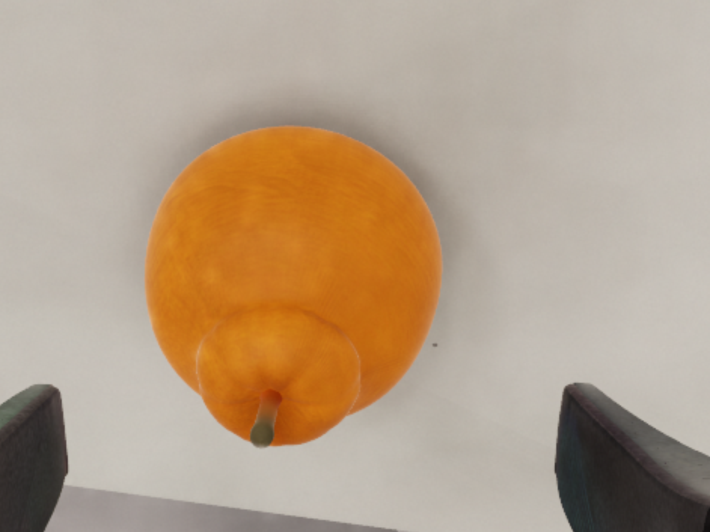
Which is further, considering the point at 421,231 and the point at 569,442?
the point at 421,231

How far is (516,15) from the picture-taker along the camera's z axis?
25.5 cm

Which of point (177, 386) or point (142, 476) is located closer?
point (177, 386)

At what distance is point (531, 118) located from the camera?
27.3 cm

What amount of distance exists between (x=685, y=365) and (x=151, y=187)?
19.0 cm

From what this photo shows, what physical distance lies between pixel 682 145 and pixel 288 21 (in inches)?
4.62

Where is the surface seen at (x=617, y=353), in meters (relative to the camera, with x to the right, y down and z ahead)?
(0.089, 0.030, 0.330)

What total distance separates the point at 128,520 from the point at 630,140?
26.5 cm

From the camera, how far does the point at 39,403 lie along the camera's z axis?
0.17 meters

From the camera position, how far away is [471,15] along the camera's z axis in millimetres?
255

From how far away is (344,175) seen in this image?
0.24 meters

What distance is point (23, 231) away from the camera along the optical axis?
0.958 feet

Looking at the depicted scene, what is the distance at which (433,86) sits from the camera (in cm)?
26.7

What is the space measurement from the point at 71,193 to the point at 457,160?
0.11 m

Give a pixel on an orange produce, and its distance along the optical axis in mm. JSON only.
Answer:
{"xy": [284, 294], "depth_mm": 231}

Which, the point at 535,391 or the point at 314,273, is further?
the point at 535,391

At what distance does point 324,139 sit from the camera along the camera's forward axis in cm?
25.2

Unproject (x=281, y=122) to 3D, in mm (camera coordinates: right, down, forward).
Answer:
(-21, -40, 272)
